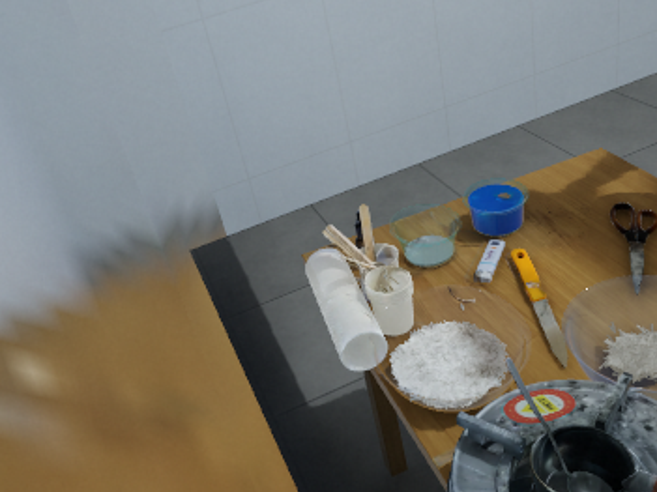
What depth does the camera see the scissors at (635, 262) at?
A) 2.1 m
B) 1.0 m
B)
what is distance of the blue container at (506, 216) to the camera
A) 1.1 m
B) 1.7 m
A)
depth check: the surface at (437, 38) vs the clear bowl at (622, 307), which is farther
A) the surface at (437, 38)
B) the clear bowl at (622, 307)
A)
I need the actual distance from the clear bowl at (622, 307) to the small black melting pot at (620, 470), not the on-screen one.
A) 0.5 m
B) 0.2 m
C) 0.9 m
D) 0.3 m
D)
What's the z-distance of the knife at (553, 337) from the camera?
A) 0.6 m
B) 0.9 m
B)
Measure the knife at (553, 337) to the scissors at (635, 262), straight line.
A) 0.4 m
B) 0.3 m
C) 0.1 m
D) 0.2 m
D)
From where this photo was taken, how far away is the small black melting pot at (620, 470)?
A) 0.7 m
B) 0.3 m
C) 0.4 m
A)
